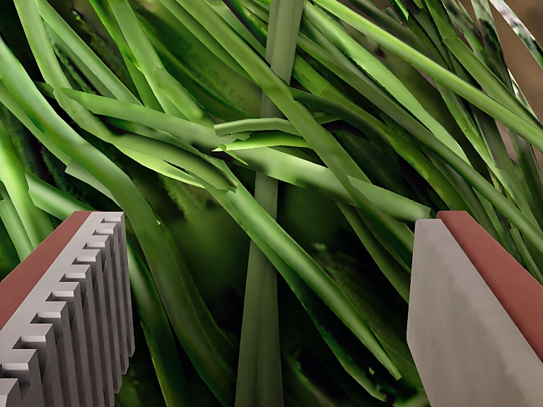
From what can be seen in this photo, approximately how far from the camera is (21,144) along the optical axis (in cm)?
16.7

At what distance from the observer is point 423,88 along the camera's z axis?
0.628 ft

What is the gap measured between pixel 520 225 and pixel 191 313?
7.4 cm

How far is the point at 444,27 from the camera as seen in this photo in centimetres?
16.4

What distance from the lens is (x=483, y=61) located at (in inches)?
6.49

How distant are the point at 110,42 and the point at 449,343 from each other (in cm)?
13.8

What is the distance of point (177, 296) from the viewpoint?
141mm

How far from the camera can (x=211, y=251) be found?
0.547 feet

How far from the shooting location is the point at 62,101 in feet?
0.482

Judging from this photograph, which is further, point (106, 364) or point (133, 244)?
point (133, 244)

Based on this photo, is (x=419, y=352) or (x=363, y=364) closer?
(x=419, y=352)

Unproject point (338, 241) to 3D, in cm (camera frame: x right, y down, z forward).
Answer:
(1.8, 1.0, 16.9)

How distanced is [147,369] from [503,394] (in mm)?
122

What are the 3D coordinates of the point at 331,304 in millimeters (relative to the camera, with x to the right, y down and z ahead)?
(13, 21, 136)

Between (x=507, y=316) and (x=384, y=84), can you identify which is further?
(x=384, y=84)

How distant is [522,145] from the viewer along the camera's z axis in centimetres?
16.6

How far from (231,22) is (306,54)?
0.073 ft

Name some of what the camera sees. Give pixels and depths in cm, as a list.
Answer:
- green chive leaf (264,164): 14.4 cm
